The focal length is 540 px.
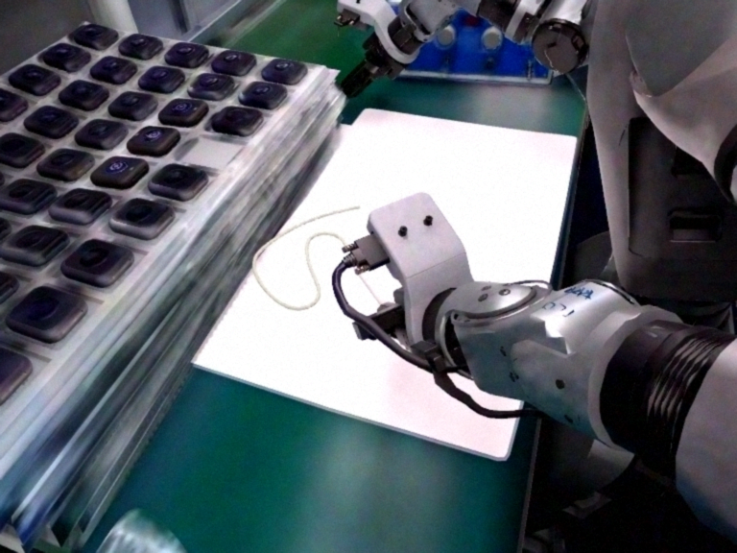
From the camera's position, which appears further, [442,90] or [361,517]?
[442,90]

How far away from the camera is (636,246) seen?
390 millimetres

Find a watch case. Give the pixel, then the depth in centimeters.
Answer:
(105, 258), 42.7 centimeters

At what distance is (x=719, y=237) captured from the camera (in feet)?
1.169

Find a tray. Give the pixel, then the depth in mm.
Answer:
(43, 493), 356 mm

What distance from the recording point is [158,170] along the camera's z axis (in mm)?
524

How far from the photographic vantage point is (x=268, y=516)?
0.404 m

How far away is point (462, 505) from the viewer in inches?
15.91

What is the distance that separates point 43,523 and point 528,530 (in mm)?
531

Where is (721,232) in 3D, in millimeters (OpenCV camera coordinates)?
(232, -29, 353)

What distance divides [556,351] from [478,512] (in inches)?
8.99

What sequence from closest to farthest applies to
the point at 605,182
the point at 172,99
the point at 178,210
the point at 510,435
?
the point at 605,182, the point at 510,435, the point at 178,210, the point at 172,99

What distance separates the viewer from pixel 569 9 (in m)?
0.558

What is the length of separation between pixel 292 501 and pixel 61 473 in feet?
0.531

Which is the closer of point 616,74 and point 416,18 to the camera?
point 616,74

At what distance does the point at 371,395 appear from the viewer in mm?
467

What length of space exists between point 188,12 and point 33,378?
810 millimetres

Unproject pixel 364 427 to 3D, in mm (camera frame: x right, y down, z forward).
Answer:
(-4, 127, 450)

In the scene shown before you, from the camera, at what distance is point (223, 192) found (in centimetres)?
50.7
